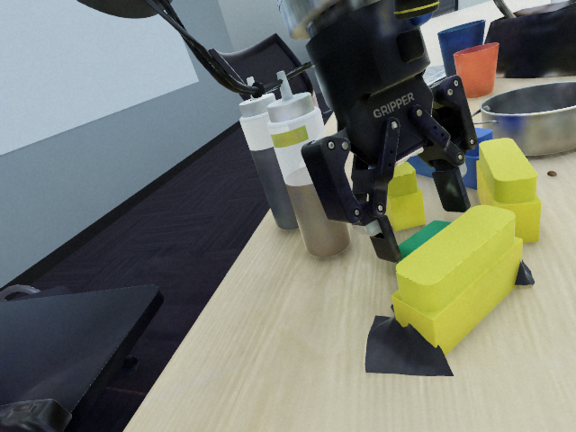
Query: Estimate the actual length of the yellow toy block at pixel (x=458, y=255).
Result: At full length, the yellow toy block at pixel (x=458, y=255) measures close to 0.099 metres.
Query: Of the orange cup at pixel (x=476, y=59) and the yellow toy block at pixel (x=458, y=255), which is a longer way from the camera?
Result: Of the orange cup at pixel (x=476, y=59) and the yellow toy block at pixel (x=458, y=255), the one farther from the camera is the orange cup.
Query: Depth of the blue cup at pixel (x=469, y=31) from the viewer?
Result: From the lens, the blue cup at pixel (x=469, y=31) is about 0.639 metres away.
